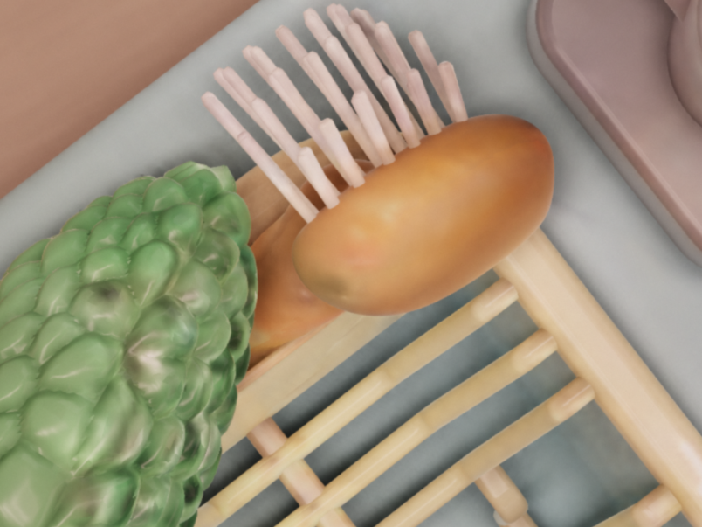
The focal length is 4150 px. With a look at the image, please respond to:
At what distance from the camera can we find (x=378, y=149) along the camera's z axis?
55.6cm

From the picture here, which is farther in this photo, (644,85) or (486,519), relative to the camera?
(486,519)

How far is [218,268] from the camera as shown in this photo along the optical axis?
1.807ft

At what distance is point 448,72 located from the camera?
56.2 cm

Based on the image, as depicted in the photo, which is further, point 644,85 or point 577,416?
point 577,416

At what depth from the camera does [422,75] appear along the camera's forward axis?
1.927 ft

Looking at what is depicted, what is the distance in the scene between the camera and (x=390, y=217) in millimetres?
548

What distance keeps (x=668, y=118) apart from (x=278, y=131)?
0.188ft

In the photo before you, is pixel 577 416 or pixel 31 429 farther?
pixel 577 416

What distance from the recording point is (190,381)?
545 millimetres

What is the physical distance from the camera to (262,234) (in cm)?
57.8

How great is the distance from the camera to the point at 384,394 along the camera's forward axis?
0.64 metres

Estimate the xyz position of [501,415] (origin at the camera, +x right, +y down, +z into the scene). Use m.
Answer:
(0.023, 0.023, 0.641)

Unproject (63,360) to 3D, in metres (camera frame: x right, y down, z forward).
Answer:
(-0.037, 0.013, 0.538)

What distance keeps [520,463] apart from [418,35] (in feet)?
0.32

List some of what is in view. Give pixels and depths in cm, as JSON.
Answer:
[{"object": "orange-brown brush", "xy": [310, 265], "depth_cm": 54.8}, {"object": "beige drying rack", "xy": [685, 468], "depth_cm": 57.8}]

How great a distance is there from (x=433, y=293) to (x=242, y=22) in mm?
58
